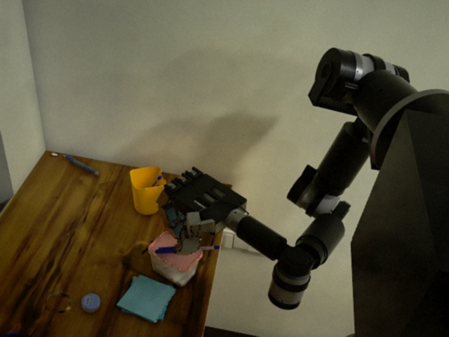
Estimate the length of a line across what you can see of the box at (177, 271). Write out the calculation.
True size ~ 9.7 cm
Edge pixels: (153, 268), (194, 274)
Size in pixels = sqrt((194 - 153)**2 + (274 - 268)**2) = 41 px
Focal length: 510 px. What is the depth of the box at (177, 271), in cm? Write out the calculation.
Depth = focal length * true size / size in pixels = 510 * 9.7 / 41 = 120.7 cm
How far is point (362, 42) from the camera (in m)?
1.120
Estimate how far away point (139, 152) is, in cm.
142.6
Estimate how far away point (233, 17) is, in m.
1.129
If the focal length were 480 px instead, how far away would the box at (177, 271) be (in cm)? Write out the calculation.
Depth = focal length * true size / size in pixels = 480 * 9.7 / 41 = 113.6 cm
